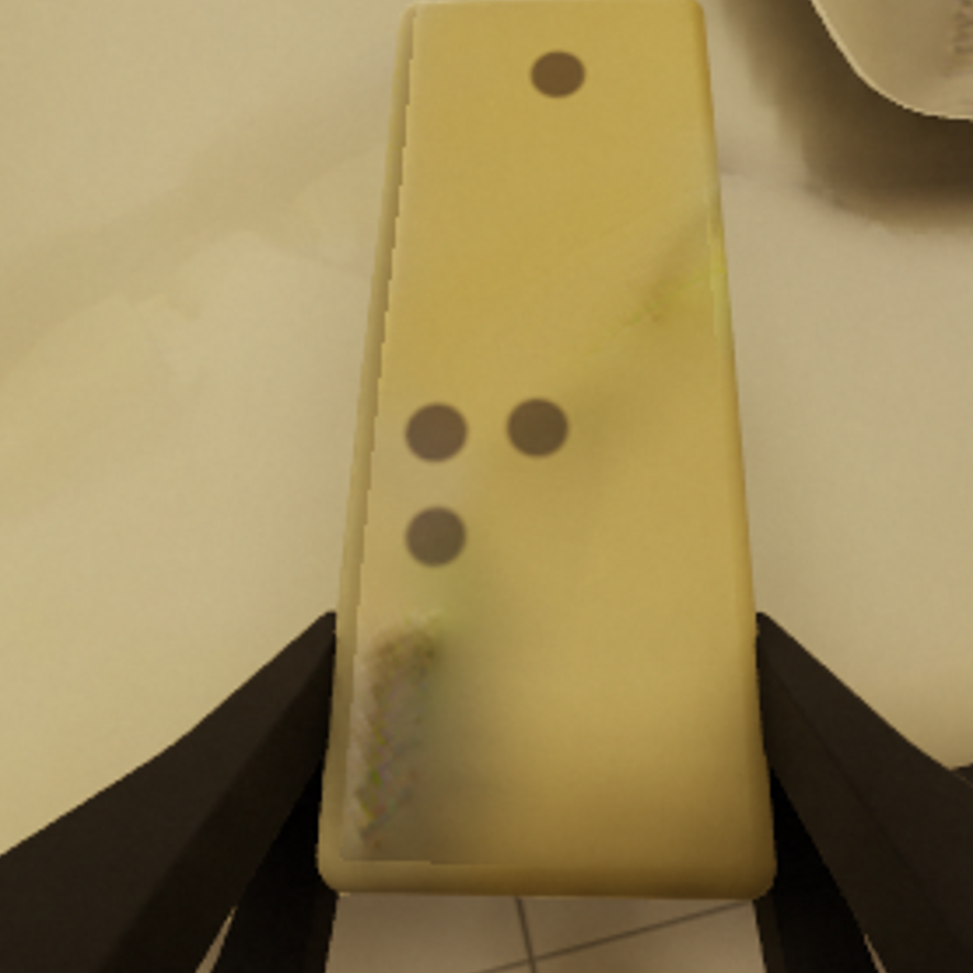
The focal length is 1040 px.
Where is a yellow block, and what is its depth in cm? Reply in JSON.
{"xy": [519, 582], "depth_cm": 10.6}
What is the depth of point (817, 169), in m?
0.196
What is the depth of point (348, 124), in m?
0.202
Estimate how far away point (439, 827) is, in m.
0.097
